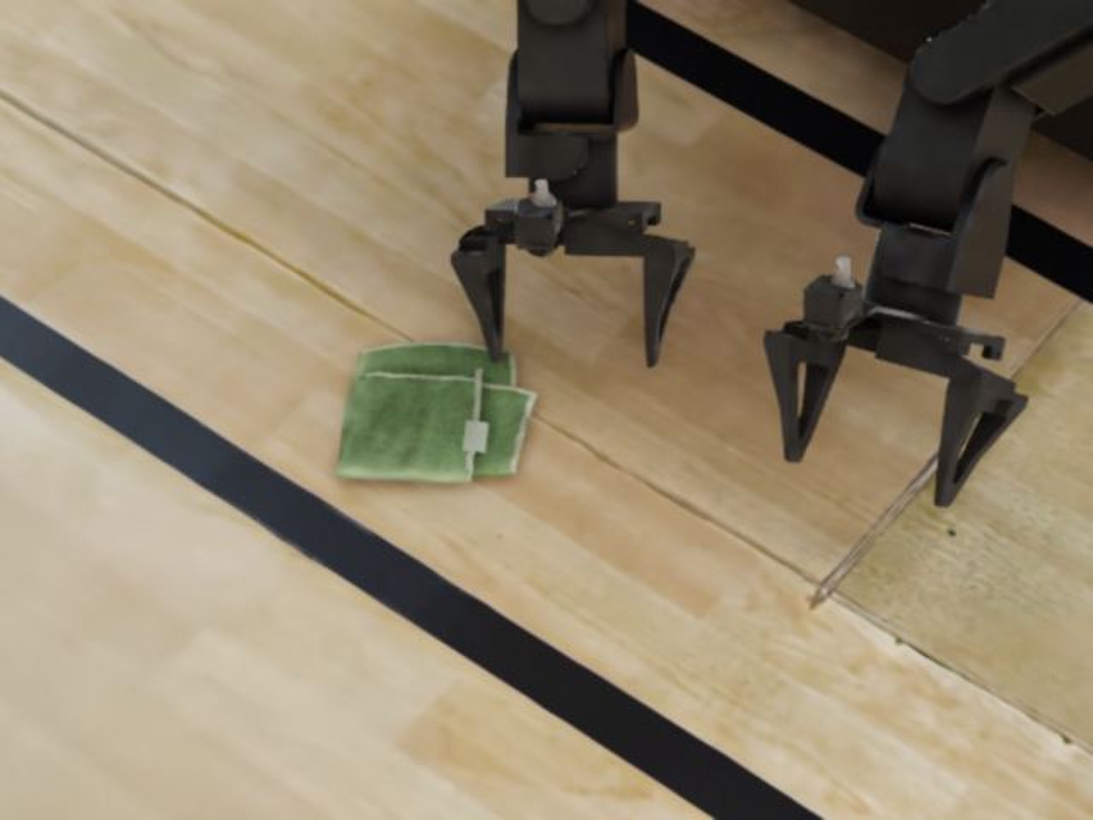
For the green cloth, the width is twelve centimetres.
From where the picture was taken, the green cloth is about two hundred thirty-eight centimetres away.
